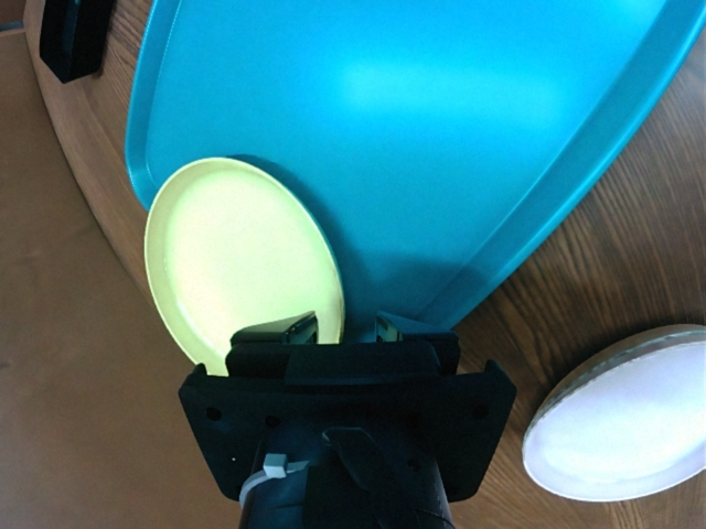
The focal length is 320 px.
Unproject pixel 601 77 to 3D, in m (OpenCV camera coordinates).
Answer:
(0.109, -0.082, 0.094)

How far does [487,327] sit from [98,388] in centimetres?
42.0

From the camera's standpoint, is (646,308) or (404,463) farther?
(646,308)

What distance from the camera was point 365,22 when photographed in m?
0.129

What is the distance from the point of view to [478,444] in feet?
0.291

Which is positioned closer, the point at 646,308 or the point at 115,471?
the point at 646,308

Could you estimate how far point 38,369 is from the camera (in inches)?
9.32

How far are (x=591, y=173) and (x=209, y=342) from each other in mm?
298

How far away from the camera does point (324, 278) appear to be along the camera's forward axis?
0.203m

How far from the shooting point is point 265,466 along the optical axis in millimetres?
60

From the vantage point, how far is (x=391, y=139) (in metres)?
0.153

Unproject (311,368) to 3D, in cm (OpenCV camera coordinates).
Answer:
(-1.2, 2.9, 8.7)

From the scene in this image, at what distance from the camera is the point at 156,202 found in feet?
0.698

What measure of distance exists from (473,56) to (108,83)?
35.5 cm

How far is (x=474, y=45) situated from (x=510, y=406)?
145 mm

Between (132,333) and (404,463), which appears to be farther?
(132,333)

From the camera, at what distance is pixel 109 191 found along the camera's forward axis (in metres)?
0.316
